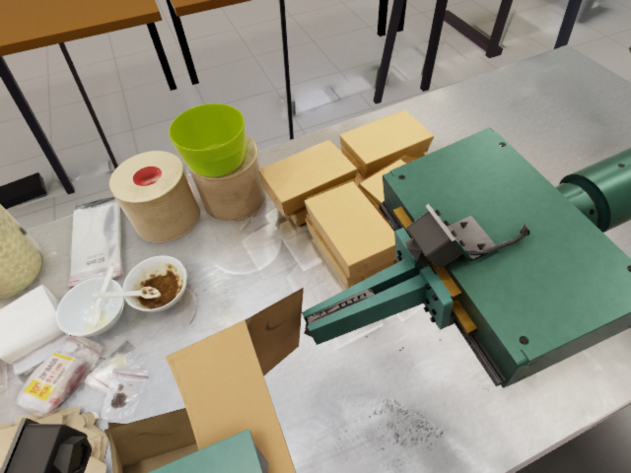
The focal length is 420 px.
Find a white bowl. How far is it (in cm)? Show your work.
Pixel: (173, 283)
Opposite edges: (123, 284), (186, 284)
Size in pixels = 186 − 123 = 63 px
Actual size ≈ 9.6 cm
Distance = focal length × actual size / size in pixels = 420 × 9.6 / 63 = 64.0 cm
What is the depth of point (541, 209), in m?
0.255
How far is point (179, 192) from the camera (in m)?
0.715
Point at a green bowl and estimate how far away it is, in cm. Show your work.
Pixel: (208, 137)
Opposite edges: (171, 140), (245, 140)
Size in pixels = 245 − 171 = 74 px
Actual size ≈ 12.0 cm
Distance = focal length × actual size / size in pixels = 420 × 12.0 / 74 = 68.1 cm
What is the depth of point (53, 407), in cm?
58.6
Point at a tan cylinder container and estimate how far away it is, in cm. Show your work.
Pixel: (180, 215)
Opposite edges: (130, 221), (195, 195)
Size in pixels = √((195 − 130)² + (221 − 195)²) = 70 px
Actual size ≈ 12.0 cm
Distance = focal length × actual size / size in pixels = 420 × 12.0 / 70 = 72.0 cm
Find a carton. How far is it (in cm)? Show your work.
Pixel: (335, 209)
Opposite edges: (329, 190), (378, 265)
Size in pixels = √((378 − 329)² + (265 − 190)²) = 90 px
Actual size ≈ 14.7 cm
Distance = focal length × actual size / size in pixels = 420 × 14.7 / 90 = 68.6 cm
